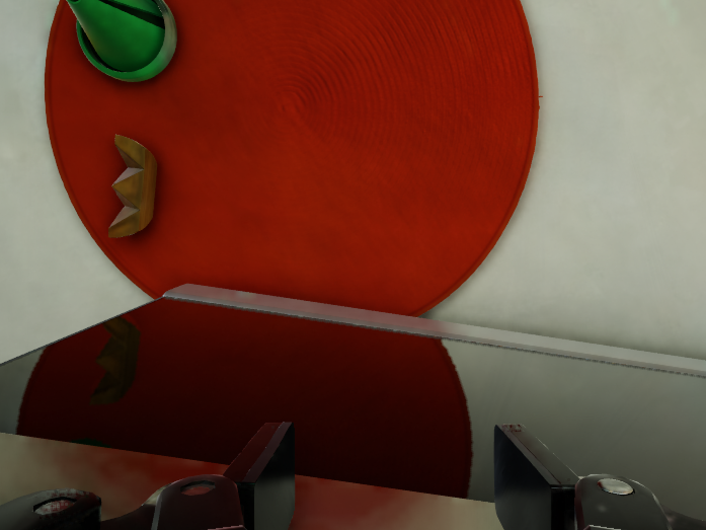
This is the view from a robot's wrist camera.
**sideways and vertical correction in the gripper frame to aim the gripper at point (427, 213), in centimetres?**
right by 3.4 cm, then up by 9.7 cm

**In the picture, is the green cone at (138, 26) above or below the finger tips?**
above

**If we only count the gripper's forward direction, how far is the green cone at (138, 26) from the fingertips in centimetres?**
21.0 cm

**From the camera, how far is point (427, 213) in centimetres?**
38.3 cm

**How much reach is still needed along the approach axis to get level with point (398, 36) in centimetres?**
23.8 cm

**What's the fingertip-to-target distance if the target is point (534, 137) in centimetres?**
31.3 cm

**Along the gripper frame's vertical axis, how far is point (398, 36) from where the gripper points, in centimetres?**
up by 22.7 cm

